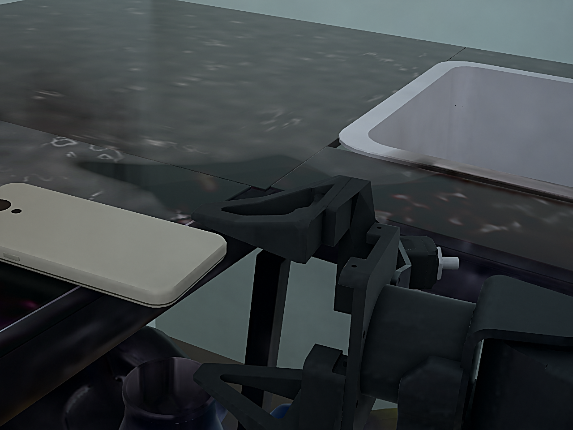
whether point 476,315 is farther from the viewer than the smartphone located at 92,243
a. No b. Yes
a
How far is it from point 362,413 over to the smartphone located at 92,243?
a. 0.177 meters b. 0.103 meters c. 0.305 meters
a
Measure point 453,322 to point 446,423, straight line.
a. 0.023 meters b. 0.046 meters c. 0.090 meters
b
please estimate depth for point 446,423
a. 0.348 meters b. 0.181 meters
a
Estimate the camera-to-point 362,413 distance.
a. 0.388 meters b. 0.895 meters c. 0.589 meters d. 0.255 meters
a
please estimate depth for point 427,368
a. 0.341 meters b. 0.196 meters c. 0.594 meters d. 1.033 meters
a
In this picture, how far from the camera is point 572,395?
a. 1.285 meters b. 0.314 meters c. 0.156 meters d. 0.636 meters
b
